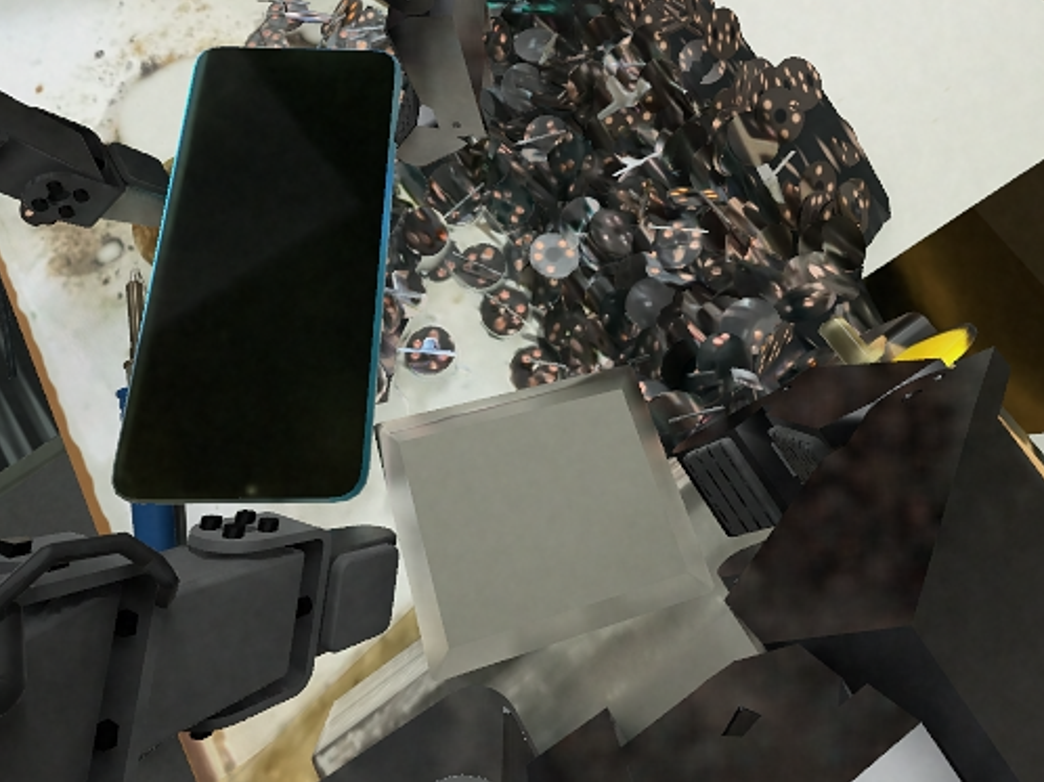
(1) Can you tell whether the phone at (290, 330) is broader than 4.8 cm? (yes/no)
Solution: Yes.
(2) Can you tell whether the grey rectangular block at (604, 518) is broader than 11 cm? (yes/no)
Solution: No.
(3) Can you tell how far the dark round disc at (426, 233) is from the camera?
Solution: It's 32.2 cm away.
